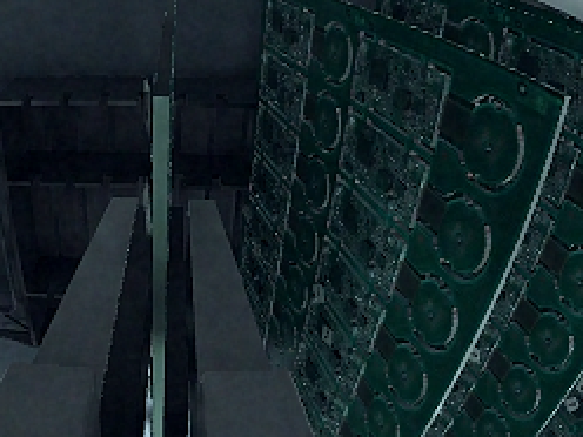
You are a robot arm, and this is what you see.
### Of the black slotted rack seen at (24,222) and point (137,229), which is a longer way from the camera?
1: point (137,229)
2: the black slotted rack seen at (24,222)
2

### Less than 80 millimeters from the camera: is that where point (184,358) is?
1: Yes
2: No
1

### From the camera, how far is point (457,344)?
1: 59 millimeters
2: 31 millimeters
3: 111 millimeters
3

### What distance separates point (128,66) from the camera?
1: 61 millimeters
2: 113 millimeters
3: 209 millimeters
3

